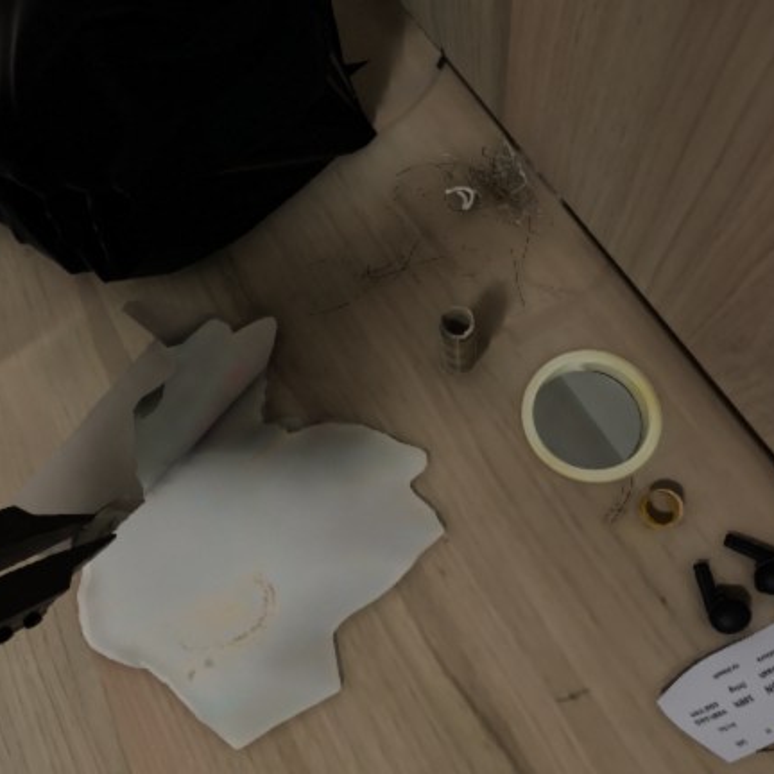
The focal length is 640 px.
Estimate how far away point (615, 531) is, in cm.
33.0
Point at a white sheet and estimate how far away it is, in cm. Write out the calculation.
Location: (196, 608)
Edges: (87, 415), (361, 608)
Size in the image = sqrt((361 - 87)^2 + (608 - 415)^2) = 335 px
Physical size: about 16.7 cm
Distance from the camera = focal length * physical size / size in the image = 640 * 16.7 / 335 = 31.9 cm
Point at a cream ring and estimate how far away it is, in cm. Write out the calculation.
Location: (592, 361)
Edges: (521, 415), (662, 415)
Size in the image = 662 - 521 = 141 px
Physical size: about 7.3 cm
Distance from the camera = focal length * physical size / size in the image = 640 * 7.3 / 141 = 33.1 cm
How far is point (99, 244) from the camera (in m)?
0.378
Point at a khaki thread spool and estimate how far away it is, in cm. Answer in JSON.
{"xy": [461, 339], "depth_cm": 30.9}
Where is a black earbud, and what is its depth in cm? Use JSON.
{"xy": [721, 613], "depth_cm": 30.0}
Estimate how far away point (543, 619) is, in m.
0.324
